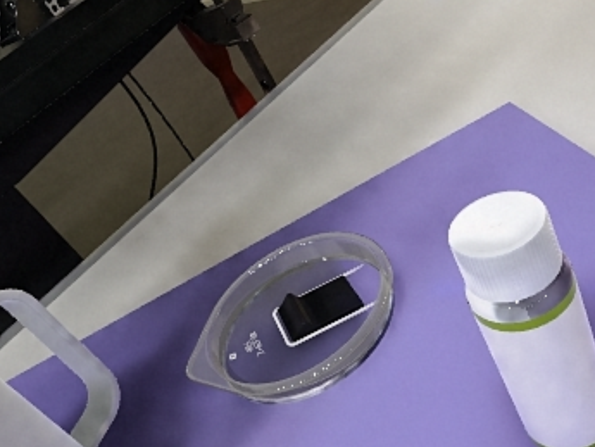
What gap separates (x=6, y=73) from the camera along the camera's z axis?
0.455m

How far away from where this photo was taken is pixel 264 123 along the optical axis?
45.1 cm

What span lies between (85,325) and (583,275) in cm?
25.9

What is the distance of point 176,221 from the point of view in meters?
0.399

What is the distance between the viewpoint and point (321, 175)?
1.173 feet

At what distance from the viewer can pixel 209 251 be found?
352 mm

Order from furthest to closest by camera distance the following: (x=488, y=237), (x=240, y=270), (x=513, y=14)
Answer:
(x=513, y=14) > (x=240, y=270) > (x=488, y=237)

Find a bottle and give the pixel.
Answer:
(573, 418)

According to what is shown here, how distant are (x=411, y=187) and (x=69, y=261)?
0.348 metres

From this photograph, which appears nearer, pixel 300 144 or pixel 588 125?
pixel 588 125

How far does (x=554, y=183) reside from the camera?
256mm

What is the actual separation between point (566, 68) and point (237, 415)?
0.232 metres

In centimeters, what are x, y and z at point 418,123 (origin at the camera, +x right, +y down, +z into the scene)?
(6.6, -5.4, 35.0)

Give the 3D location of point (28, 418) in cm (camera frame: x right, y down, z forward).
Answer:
(-8.1, 5.9, 19.4)

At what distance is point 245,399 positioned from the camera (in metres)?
0.246

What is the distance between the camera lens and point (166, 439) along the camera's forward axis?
9.84 inches

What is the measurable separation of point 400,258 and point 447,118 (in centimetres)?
10.7
